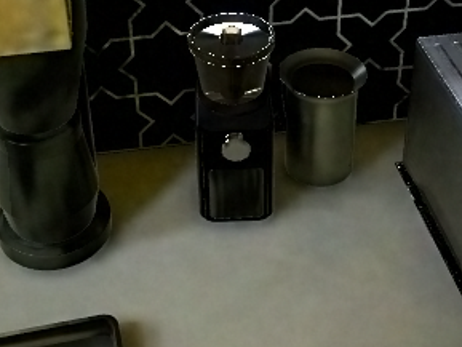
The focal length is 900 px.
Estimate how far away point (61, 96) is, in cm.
114.5
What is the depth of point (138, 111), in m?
1.44
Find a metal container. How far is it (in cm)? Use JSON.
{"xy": [320, 136], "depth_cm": 133.2}
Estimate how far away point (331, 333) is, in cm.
115.2
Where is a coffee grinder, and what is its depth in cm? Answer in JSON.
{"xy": [238, 99], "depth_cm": 126.2}
